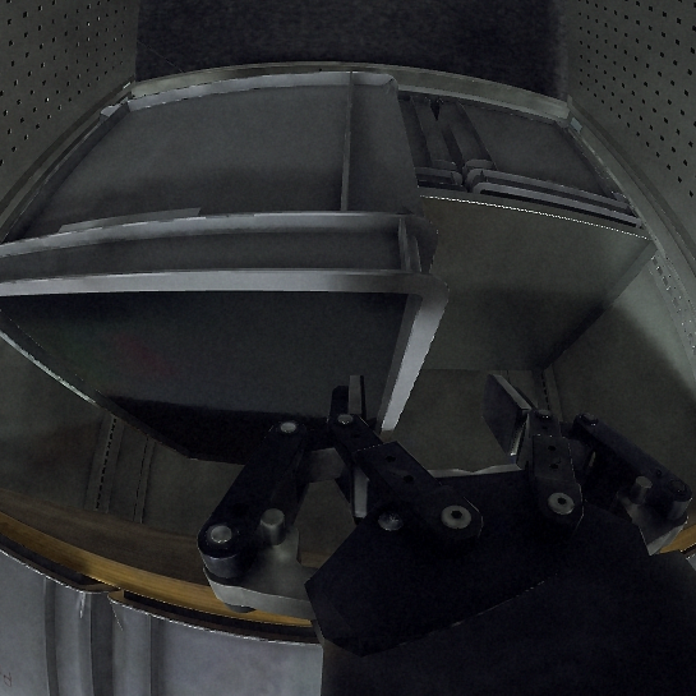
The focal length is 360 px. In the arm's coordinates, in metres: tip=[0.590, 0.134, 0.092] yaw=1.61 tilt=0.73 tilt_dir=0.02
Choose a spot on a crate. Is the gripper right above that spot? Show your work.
Crate: at (219, 336)
Where the gripper would land: (416, 312)
Offset right in the image ~ -0.130 m
Offset up in the image ~ -0.056 m
Image right, in the arm's axes = (cos(yaw), sin(yaw)) = (cos(1.61), sin(1.61)) = (-0.039, 0.999)
Image up, in the arm's axes = (-sin(yaw), cos(yaw)) = (-0.999, -0.039)
Move = offset right * image right + offset up * image up = -0.130 * (-0.039, 0.999) + (-0.056) * (-0.999, -0.039) = (0.061, -0.128) m
Target = tip + move = (0.590, 0.134) + (0.061, -0.128) = (0.651, 0.006) m
Length of the move = sqrt(0.061**2 + (-0.128)**2) = 0.142 m
Lined up (within 0.02 m)? 0.142 >= 0.02, so no
